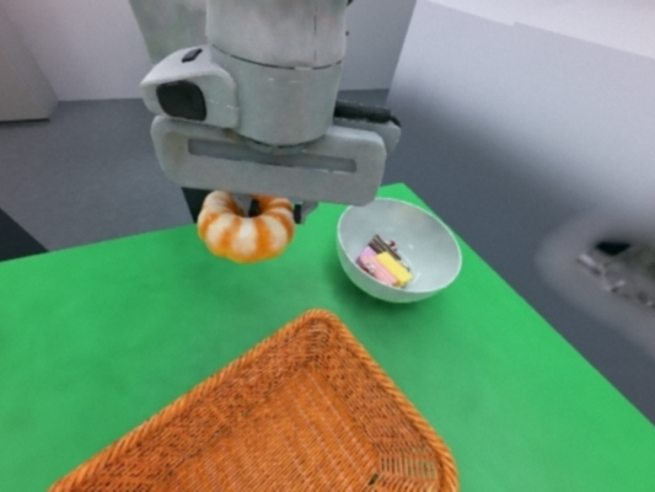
Query: is the spot at (386, 458) closer than 70 centimeters to the camera
Result: yes
Query: farther from camera: the spot at (483, 431) than the spot at (144, 406)?
Result: yes
Query: Which has the lower depth value, the spot at (284, 224) or the spot at (451, 260)?
Result: spot at (284, 224)
Query: In this picture, how far from the camera is the spot at (82, 365), in cm? Digits only.
Result: 29.6
